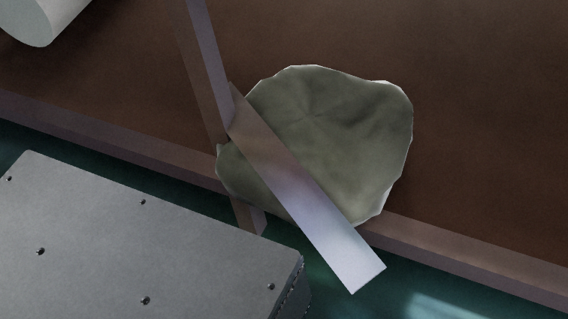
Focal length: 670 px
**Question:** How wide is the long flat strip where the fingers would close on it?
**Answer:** 61 mm.

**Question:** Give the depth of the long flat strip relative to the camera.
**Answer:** 986 mm.

